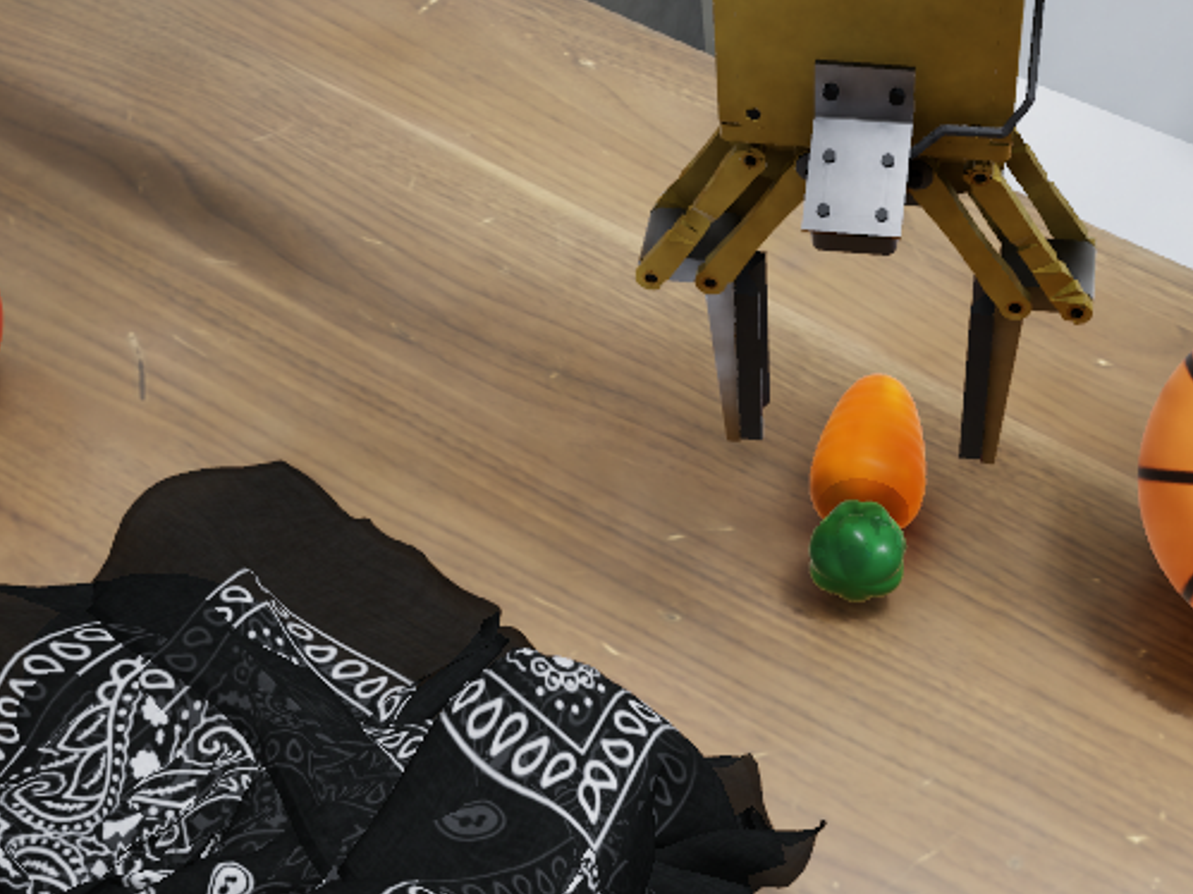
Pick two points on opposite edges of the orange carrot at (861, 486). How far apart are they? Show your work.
Actual size ≈ 3.9 cm
Opposite edges: (810, 485), (925, 489)
Size in pixels = √((925 − 810)² + (489 − 485)²) = 115 px
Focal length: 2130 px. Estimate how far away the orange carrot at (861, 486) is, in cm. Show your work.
Distance from the camera = focal length × actual size ÷ size in pixels = 2130 × 3.9 ÷ 115 = 72.2 cm
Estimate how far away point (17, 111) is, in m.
0.904
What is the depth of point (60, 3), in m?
0.951
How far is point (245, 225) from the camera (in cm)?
85.7
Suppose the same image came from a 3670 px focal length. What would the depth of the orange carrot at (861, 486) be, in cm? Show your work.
Distance from the camera = focal length × actual size ÷ size in pixels = 3670 × 3.9 ÷ 115 = 124.5 cm
